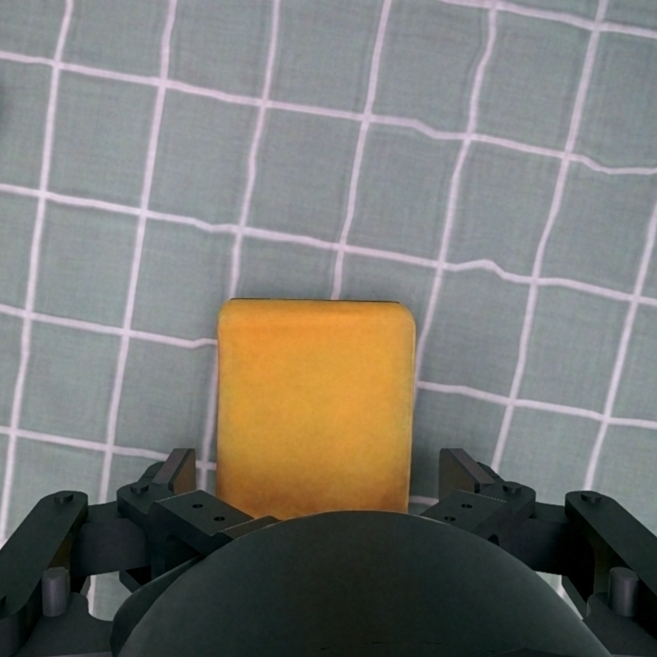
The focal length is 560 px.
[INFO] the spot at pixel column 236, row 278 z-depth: 21.9 cm.
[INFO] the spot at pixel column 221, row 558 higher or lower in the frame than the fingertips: Lower.
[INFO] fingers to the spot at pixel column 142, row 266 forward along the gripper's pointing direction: 2.2 cm.
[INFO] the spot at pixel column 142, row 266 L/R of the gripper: Left.
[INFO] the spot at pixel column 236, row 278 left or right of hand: Left.
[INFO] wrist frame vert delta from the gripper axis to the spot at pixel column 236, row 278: 6.9 cm up.
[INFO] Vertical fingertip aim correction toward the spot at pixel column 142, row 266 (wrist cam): Up.
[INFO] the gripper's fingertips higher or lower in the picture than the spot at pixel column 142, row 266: Lower.
